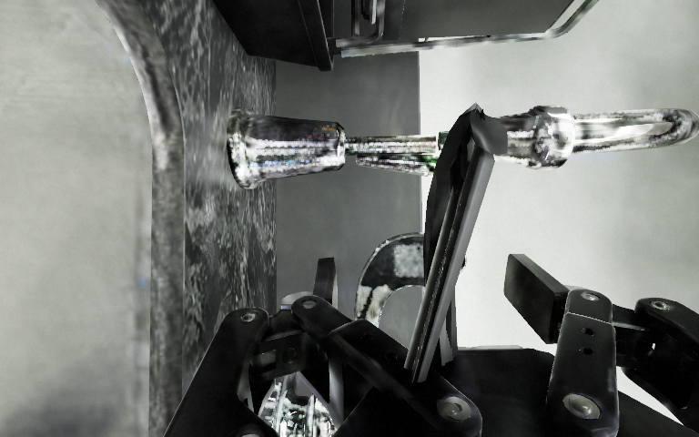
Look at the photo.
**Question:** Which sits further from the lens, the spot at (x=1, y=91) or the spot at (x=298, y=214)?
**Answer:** The spot at (x=298, y=214)

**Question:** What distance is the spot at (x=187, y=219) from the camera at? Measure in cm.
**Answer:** 12.4 cm

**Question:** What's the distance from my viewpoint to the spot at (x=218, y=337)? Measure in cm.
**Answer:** 9.7 cm

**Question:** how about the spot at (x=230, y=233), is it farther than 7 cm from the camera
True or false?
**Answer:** True

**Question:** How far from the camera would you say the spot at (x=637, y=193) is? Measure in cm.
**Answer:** 24.4 cm

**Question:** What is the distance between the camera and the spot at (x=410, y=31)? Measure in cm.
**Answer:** 16.8 cm

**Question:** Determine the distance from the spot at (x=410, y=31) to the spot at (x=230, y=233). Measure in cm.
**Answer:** 13.2 cm

